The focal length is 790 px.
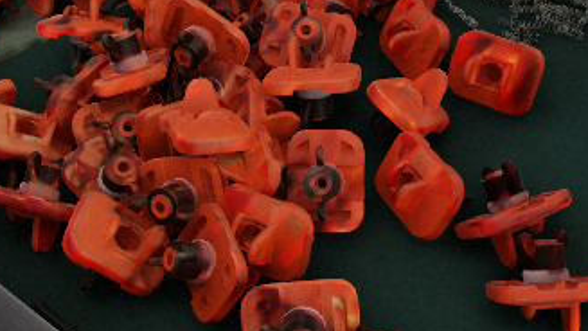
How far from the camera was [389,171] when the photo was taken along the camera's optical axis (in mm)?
273

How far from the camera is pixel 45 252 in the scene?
0.284 m

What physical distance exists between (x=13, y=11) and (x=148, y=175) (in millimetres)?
155

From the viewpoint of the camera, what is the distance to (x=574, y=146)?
29.7 cm

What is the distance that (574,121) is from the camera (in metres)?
0.306

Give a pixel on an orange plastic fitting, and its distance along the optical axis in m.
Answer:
(500, 193), 0.257 m

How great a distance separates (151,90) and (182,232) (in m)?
0.067

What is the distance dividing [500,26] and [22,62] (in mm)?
215

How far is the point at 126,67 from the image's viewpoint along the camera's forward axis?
0.982 feet

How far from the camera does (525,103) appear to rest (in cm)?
30.3

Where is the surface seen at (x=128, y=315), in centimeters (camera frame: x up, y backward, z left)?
(-5.0, -26.2, 5.5)

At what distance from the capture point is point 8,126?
0.983ft

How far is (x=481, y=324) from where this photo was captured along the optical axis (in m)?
0.248

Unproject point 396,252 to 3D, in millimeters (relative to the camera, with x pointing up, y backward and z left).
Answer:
(-30, -270, -36)
